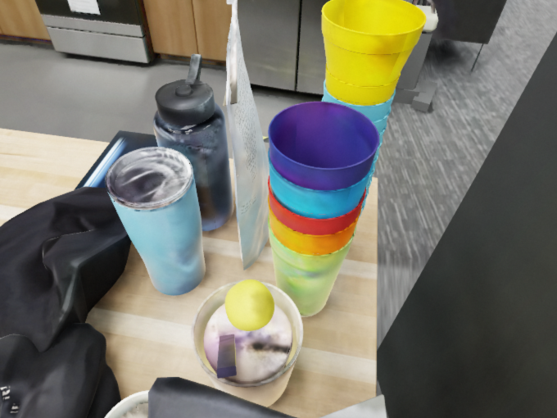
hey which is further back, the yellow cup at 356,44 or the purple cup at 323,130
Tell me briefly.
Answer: The purple cup.
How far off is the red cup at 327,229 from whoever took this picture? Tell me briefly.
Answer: 33.1 centimetres.
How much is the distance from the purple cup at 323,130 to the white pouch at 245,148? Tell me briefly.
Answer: Looks like 8.4 centimetres.
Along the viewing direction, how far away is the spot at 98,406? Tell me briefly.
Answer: That's 36.9 centimetres.
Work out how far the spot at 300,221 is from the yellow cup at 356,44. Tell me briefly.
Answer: roughly 15.0 centimetres
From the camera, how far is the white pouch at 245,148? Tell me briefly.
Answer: Looks like 39.1 centimetres.
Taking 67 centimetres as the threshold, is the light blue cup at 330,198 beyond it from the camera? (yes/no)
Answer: no
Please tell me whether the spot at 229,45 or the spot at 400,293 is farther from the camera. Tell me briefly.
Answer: Farther: the spot at 400,293
